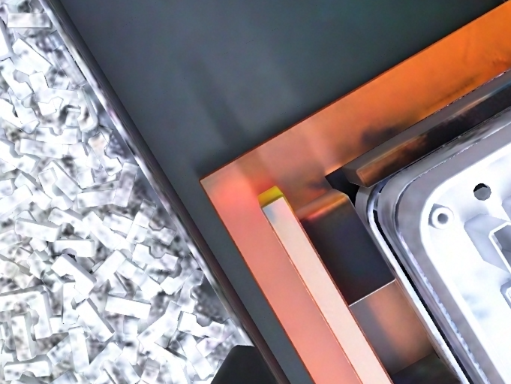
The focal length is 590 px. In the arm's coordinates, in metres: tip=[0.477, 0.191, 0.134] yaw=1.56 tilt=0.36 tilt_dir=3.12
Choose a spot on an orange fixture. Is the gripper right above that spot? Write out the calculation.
Orange fixture: pixel (314, 239)
Spot straight below the gripper: (243, 252)
Error right in the image: about 0.024 m
Error up in the image: about 0.012 m
Image right, in the arm's axes = (cos(yaw), sin(yaw)) = (cos(1.56), sin(1.56)) = (0.011, 1.000)
Image up, in the arm's axes = (-sin(yaw), cos(yaw)) = (-1.000, 0.011)
Move = error right * image right + error up * image up = 0.024 * (0.011, 1.000) + 0.012 * (-1.000, 0.011) = (-0.012, 0.024) m
Goal = tip + move = (0.477, 0.191) + (-0.012, 0.024) = (0.465, 0.215) m
Length of the move = sqrt((-0.012)^2 + 0.024^2) = 0.027 m
Lined up (within 0.02 m)? 0.027 >= 0.02, so no
